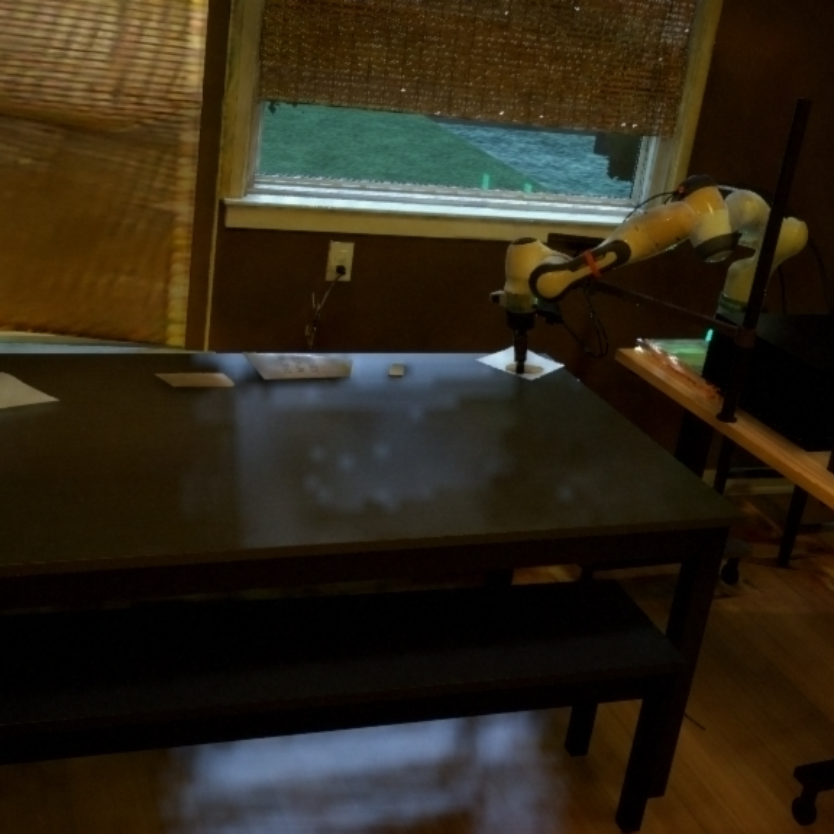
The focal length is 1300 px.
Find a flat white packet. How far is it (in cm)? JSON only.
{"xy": [267, 369], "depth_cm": 304.8}
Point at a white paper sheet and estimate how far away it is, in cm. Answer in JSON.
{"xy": [504, 356], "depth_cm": 345.8}
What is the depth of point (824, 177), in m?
4.356
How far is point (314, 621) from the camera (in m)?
2.637
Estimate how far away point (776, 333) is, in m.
3.169
